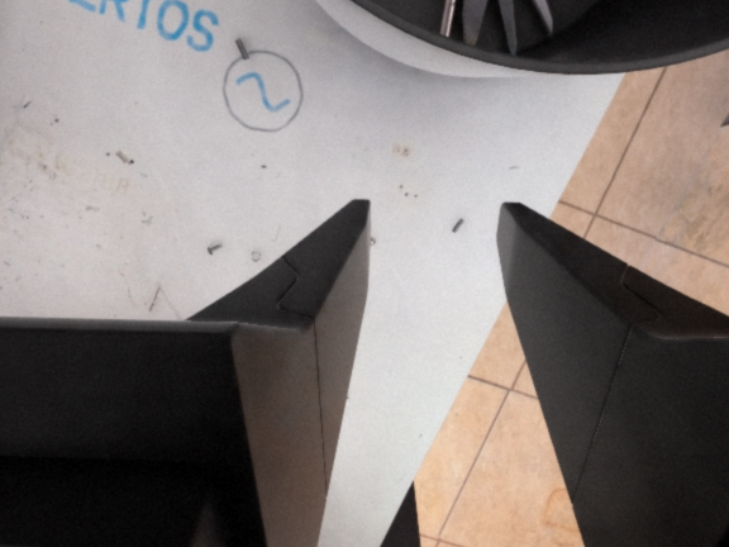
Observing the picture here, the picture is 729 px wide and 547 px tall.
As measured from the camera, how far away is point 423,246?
0.925ft

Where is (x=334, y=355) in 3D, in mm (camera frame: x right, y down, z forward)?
(-4, 10, 77)

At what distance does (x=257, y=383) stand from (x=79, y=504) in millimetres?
17

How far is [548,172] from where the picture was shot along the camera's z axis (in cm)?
26.2

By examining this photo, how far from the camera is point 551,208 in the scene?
0.271 meters

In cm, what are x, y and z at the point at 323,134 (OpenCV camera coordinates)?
(-2.1, -8.3, 25.6)

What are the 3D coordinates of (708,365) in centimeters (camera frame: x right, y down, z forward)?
(3.4, 0.8, 4.8)

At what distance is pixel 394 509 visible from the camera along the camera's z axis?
1.182 ft

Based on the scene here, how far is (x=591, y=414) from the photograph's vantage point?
0.072 meters

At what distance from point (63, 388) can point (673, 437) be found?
0.060 meters

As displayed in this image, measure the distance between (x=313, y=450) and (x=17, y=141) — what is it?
0.929 feet

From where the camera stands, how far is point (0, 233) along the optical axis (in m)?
0.283

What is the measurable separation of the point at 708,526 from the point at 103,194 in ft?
0.969

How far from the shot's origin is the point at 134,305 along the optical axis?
30.1 cm

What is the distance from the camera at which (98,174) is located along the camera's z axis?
0.879ft

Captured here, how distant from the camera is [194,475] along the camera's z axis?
46 millimetres
